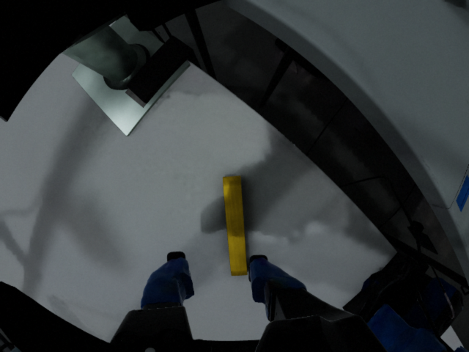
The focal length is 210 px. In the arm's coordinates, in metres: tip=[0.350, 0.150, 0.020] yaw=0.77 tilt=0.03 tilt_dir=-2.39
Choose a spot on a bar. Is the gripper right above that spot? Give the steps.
Bar: at (233, 211)
Where the gripper would land: (226, 236)
Error right in the image: about 0.005 m
Error up in the image: about 0.023 m
Image right, in the arm's axes = (cos(yaw), sin(yaw)) = (cos(0.77), sin(0.77)) = (0.718, 0.696)
Image up, in the arm's axes = (-sin(yaw), cos(yaw)) = (-0.696, 0.718)
Move = error right * image right + error up * image up = 0.005 * (0.718, 0.696) + 0.023 * (-0.696, 0.718) = (-0.012, 0.020) m
New position = tip + move = (0.350, 0.150) + (-0.012, 0.020) = (0.338, 0.170) m
Distance to move = sqrt((-0.012)^2 + 0.020^2) = 0.023 m
Lined up (within 0.02 m)? 0.023 >= 0.02, so no
